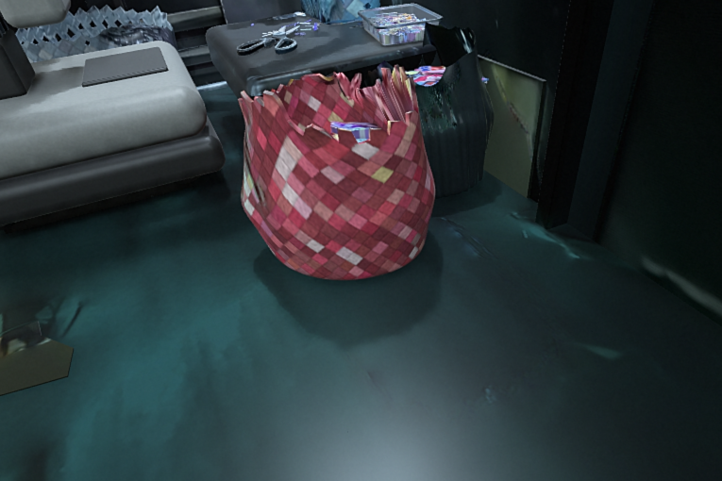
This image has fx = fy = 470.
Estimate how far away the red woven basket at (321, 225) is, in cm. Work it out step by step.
Physical size ≈ 25.4 cm
Edges: (241, 187), (429, 166)
Size in pixels = sqrt((429 - 241)^2 + (187 - 166)^2) = 189 px
Depth = focal length * physical size / size in pixels = 470 * 25.4 / 189 = 63.2 cm
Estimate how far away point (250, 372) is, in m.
0.571
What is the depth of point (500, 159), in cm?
85.8
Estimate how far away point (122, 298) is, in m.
0.700
